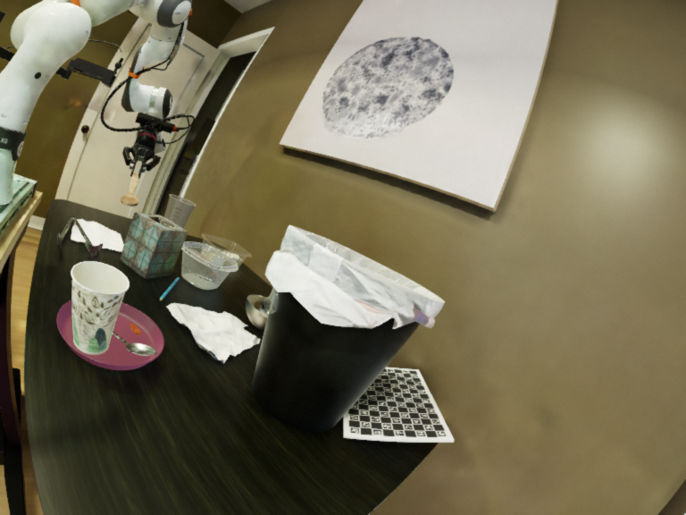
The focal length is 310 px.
farther one between the surface at (x=201, y=173) and the trash bin seen at (x=333, y=350) ... surface at (x=201, y=173)
camera-to-white patterned paper cup seen at (x=90, y=316) distance (mm) ... 302
which nearer the crumpled white tissue seen at (x=215, y=341) vs the tissue box seen at (x=163, y=248) ... crumpled white tissue
true distance the white patterned paper cup seen at (x=90, y=316) to the crumpled white tissue seen at (x=215, y=341) (mm) ... 284
camera-to-surface at (x=50, y=382) distance (mm) ... 233
direct distance the trash bin seen at (x=333, y=350)–the tissue box seen at (x=163, y=248) (mm) ... 522
farther one between the surface at (x=151, y=232) and the surface at (x=414, y=338) ... surface at (x=414, y=338)
the surface at (x=651, y=110) observed depth (mm) ... 466
